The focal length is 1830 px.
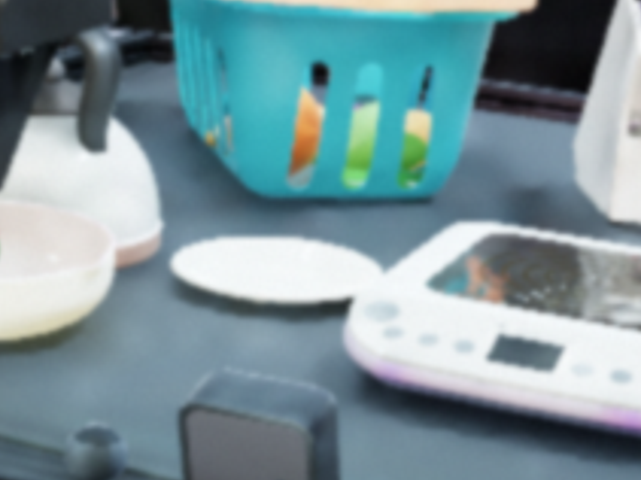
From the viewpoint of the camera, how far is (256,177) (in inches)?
39.40

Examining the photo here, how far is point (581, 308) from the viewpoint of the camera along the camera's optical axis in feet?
2.44

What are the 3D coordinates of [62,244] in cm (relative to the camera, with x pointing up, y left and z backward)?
(-0.2, 11.6, -82.0)

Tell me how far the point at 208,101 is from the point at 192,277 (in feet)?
0.82

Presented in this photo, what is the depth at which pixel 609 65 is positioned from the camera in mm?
1028

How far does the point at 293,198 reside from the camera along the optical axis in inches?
40.20

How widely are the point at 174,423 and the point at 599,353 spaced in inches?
6.49

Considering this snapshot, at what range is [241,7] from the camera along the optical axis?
0.95 m

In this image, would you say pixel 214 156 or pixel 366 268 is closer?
pixel 366 268

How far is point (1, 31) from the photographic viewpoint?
25.21 inches

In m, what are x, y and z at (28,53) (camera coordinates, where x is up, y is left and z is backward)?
(0.072, 0.112, -0.701)

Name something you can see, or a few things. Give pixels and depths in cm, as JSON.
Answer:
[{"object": "toy pan", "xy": [53, 262], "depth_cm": 82.0}, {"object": "toy plate", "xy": [250, 274], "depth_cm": 86.3}, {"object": "toy cooker", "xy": [484, 338], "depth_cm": 71.4}]

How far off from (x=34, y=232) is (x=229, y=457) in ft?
0.90

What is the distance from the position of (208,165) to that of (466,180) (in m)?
0.15

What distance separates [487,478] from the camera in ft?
2.14

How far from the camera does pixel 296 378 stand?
738 mm
